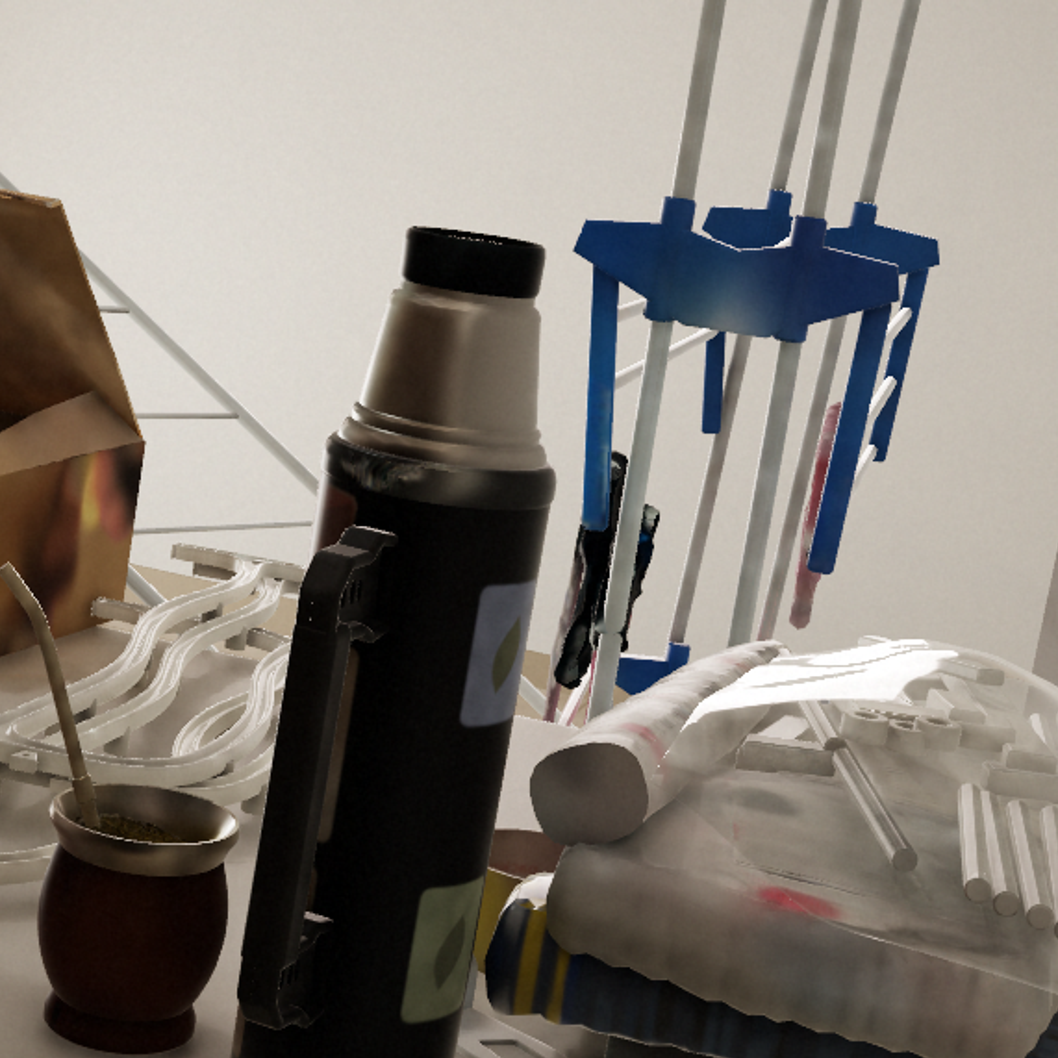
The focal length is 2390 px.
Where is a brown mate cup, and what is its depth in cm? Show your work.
Pixel: (151, 877)
Edges: (116, 1053), (149, 785)
Span in pixels = √((149 − 116)² + (1053 − 785)²) = 270 px
True span ≈ 11.7 cm
Distance = focal length × true span ÷ span in pixels = 2390 × 11.7 ÷ 270 = 103.6 cm
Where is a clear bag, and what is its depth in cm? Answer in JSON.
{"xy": [856, 775], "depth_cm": 98.0}
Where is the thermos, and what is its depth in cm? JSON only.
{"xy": [434, 560], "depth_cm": 89.0}
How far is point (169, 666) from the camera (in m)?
1.493
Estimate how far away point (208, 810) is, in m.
1.018
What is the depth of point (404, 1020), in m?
0.929
